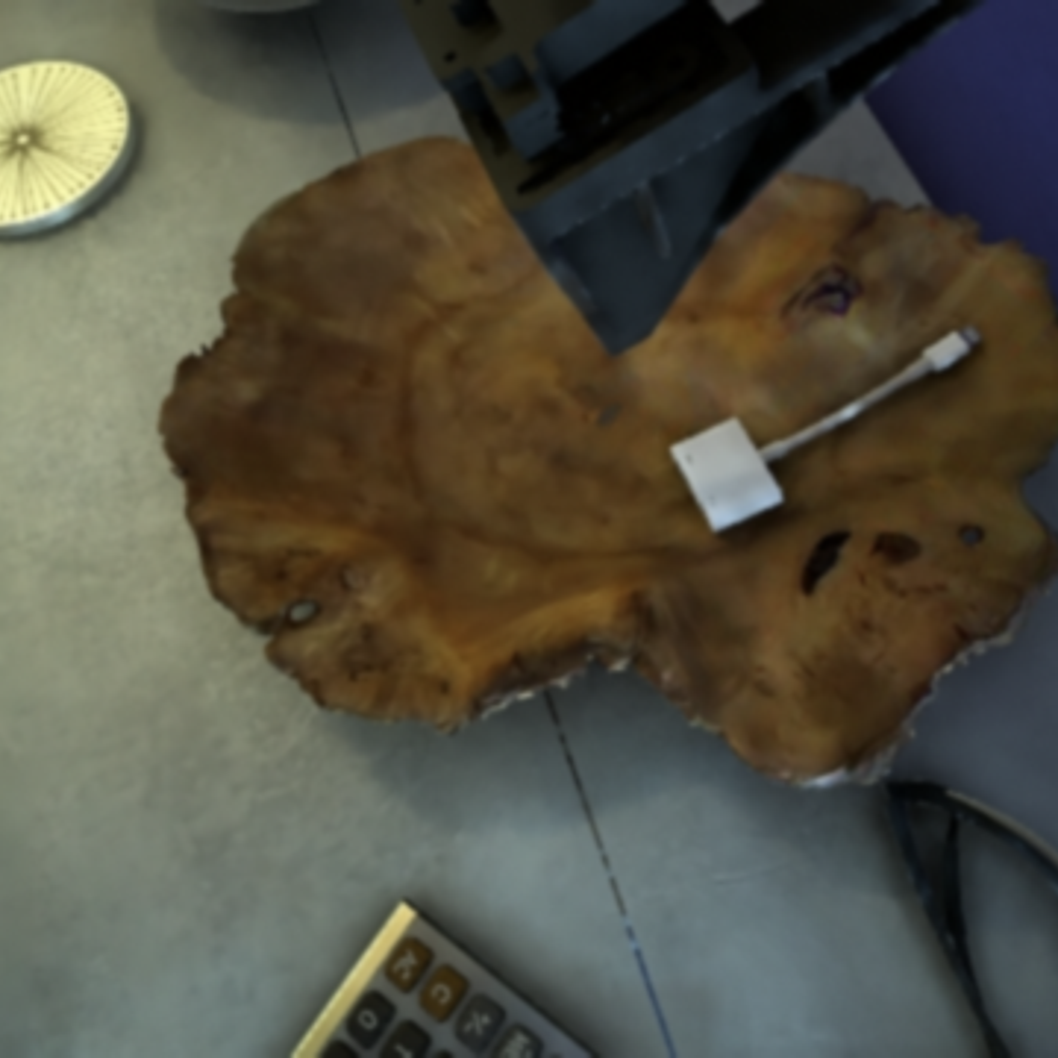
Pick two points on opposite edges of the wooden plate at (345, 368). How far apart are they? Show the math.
Physical size ≈ 29.1 cm
Opposite edges: (173, 390), (1039, 514)
Apparent size = sqrt((1039 - 173)^2 + (514 - 390)^2) = 875 px
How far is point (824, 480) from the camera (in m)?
0.36
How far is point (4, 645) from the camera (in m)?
0.38
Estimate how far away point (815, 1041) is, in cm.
30.5
